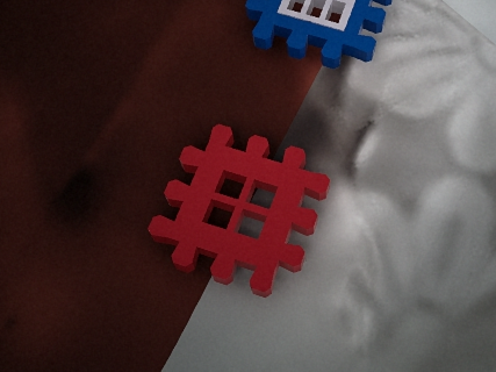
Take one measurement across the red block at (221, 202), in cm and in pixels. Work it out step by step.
True size ≈ 4.8 cm
Endpoints: (167, 183), (312, 234)
Apparent size = sqrt((312 - 167)^2 + (234 - 183)^2) = 154 px
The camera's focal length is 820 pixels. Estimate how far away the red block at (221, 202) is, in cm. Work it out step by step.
Depth = focal length * true size / apparent size = 820 * 4.8 / 154 = 25.6 cm
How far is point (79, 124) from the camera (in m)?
0.273
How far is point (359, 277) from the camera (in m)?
0.251
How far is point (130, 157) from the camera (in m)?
0.268
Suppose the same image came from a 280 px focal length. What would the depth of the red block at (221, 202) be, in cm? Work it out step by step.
Depth = focal length * true size / apparent size = 280 * 4.8 / 154 = 8.7 cm
